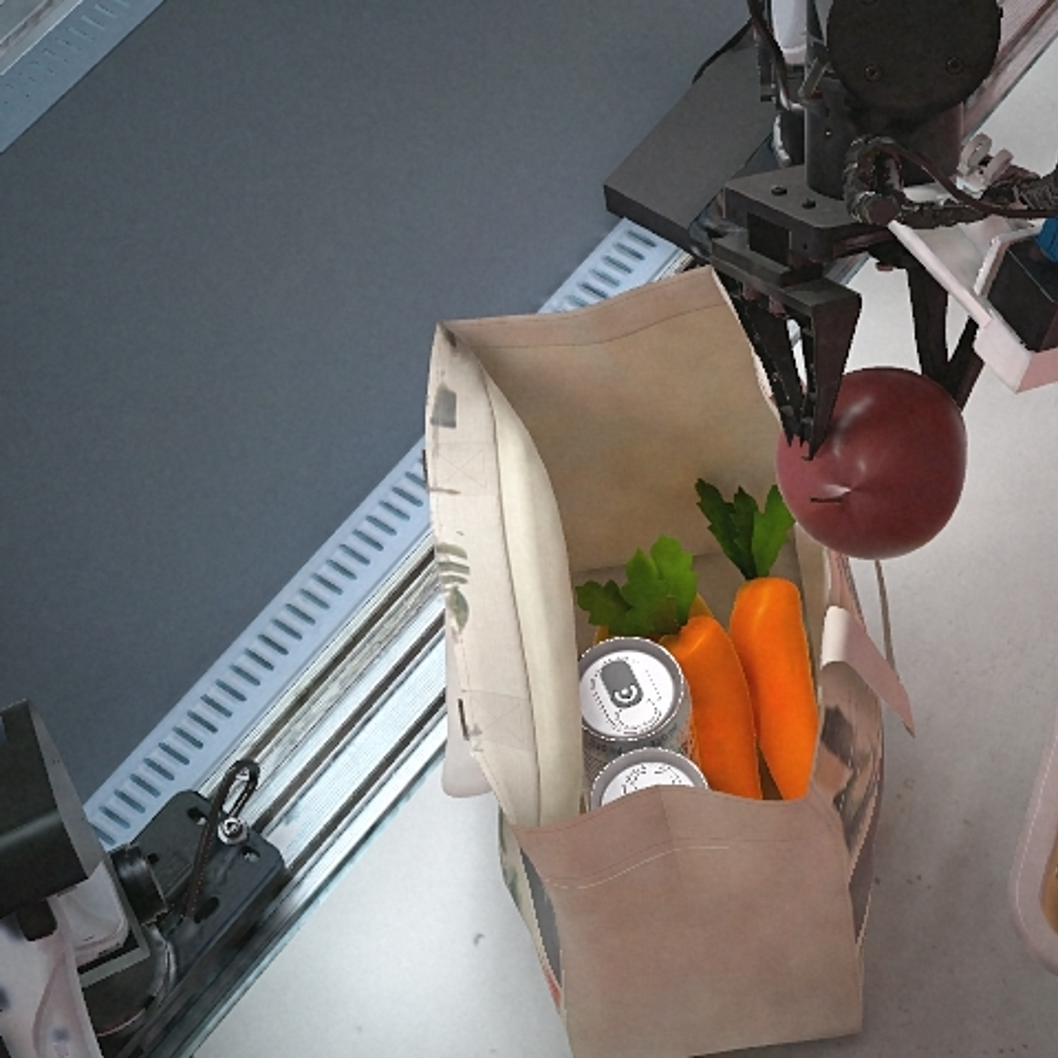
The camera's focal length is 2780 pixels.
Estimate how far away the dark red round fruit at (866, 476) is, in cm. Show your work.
Physical size ≈ 7.6 cm
Edge pixels: (806, 532), (952, 397)
Size in the image = √((952 − 806)² + (532 − 397)²) = 199 px
Distance from the camera = focal length × physical size / size in the image = 2780 × 7.6 / 199 = 106.2 cm
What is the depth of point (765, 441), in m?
1.362
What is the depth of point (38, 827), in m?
0.887
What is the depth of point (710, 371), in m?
1.301
